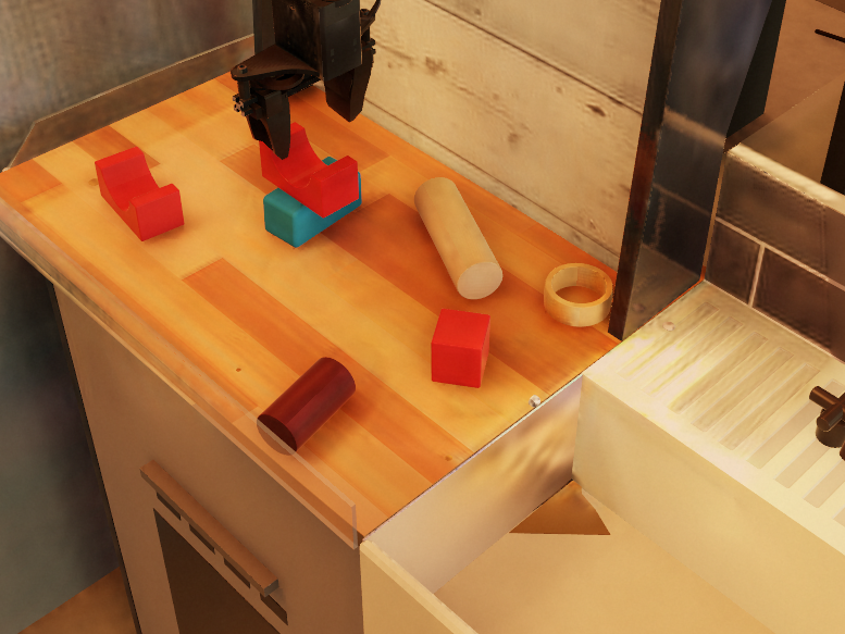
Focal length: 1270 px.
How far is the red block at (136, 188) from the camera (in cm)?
85.1
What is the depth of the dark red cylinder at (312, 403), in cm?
65.9
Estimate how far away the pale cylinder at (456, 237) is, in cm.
78.4
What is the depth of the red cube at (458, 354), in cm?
72.1
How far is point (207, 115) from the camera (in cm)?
91.0
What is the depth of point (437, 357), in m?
0.70
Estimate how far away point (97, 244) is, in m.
0.80
